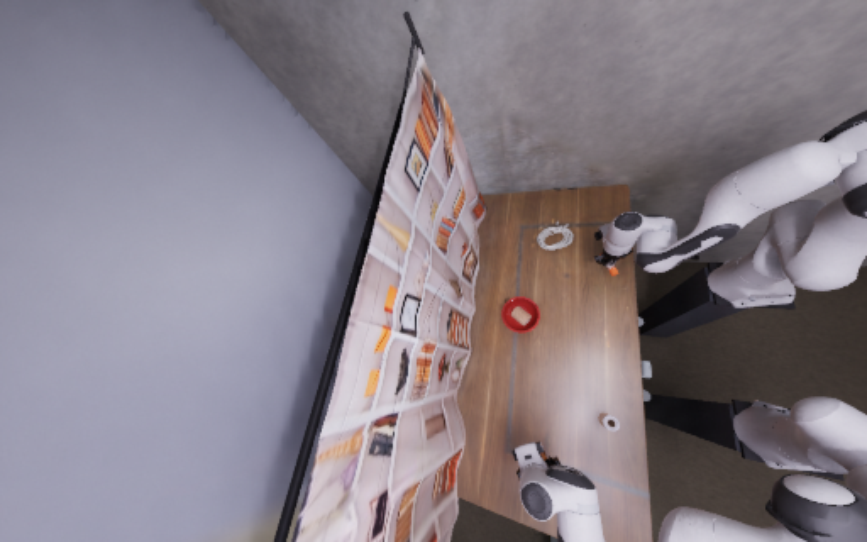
**Question:** Would a 30 centimetres slot accommodate the red bowl widthwise? Answer yes or no.
**Answer:** Yes.

**Question:** Give me the range from the camera to the red bowl. [centimeters]
**Answer:** 122

